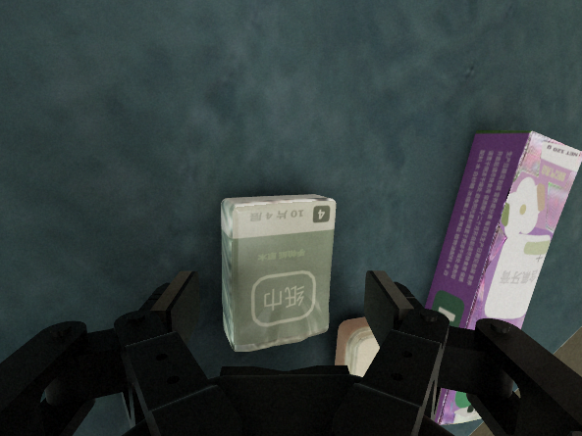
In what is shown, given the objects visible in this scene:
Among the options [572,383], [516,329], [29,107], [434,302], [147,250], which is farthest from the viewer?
[434,302]

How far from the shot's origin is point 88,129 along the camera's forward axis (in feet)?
0.470

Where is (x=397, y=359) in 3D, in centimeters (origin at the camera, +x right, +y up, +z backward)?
(2.4, -3.2, -7.8)

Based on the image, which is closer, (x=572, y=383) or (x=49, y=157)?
(x=572, y=383)

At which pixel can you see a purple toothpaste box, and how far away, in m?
[494, 263], 0.209 m

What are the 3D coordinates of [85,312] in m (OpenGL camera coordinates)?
(-0.093, -0.043, -0.159)

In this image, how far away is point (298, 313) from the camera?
0.175 metres

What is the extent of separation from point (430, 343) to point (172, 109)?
0.135m

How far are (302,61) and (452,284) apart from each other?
0.163 metres

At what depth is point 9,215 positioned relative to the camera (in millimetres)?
140

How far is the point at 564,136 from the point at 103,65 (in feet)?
0.992

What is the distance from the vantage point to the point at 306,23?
6.58 inches

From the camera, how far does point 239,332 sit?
0.164 meters

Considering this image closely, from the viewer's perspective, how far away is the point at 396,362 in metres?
0.077

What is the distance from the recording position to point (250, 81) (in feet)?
0.536

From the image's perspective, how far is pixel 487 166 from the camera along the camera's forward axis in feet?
0.698

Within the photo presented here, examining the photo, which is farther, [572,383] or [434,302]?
[434,302]

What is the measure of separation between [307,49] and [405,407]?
0.159 m
